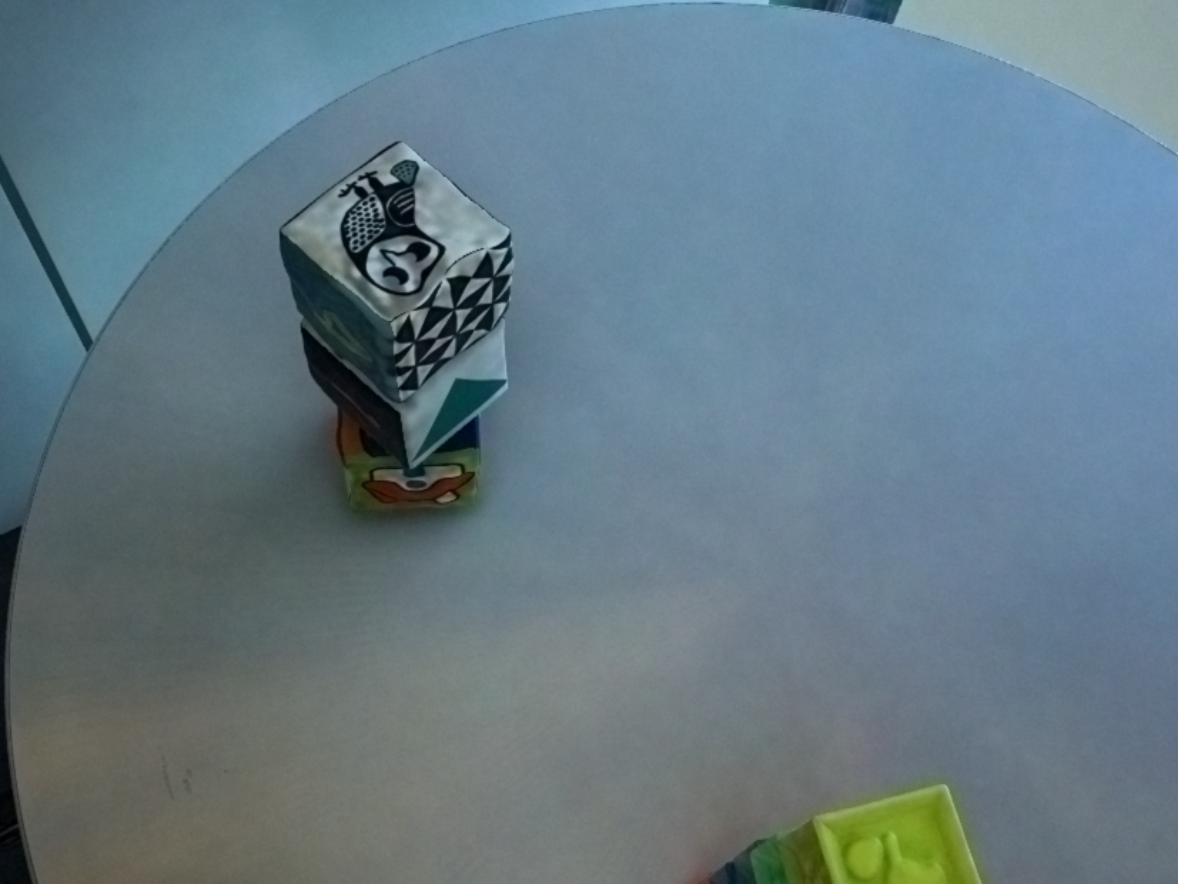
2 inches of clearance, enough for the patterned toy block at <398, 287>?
Nope

